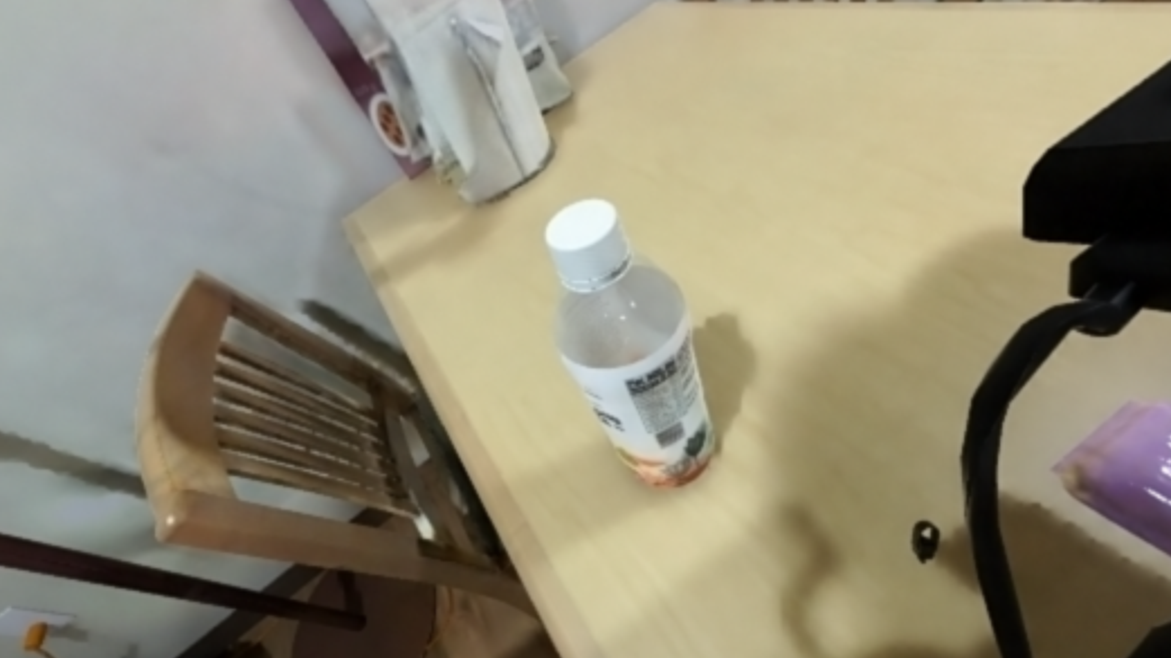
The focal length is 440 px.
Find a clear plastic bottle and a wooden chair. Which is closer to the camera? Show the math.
Clear plastic bottle: pixel (659, 398), depth ≈ 21.8 cm
Wooden chair: pixel (167, 459), depth ≈ 38.9 cm
Comparison: 21.8 < 38.9
Closer: clear plastic bottle
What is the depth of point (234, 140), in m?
0.677
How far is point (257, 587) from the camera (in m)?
1.204
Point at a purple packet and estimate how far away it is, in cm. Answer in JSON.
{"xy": [1169, 472], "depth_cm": 17.3}
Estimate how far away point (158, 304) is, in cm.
74.0
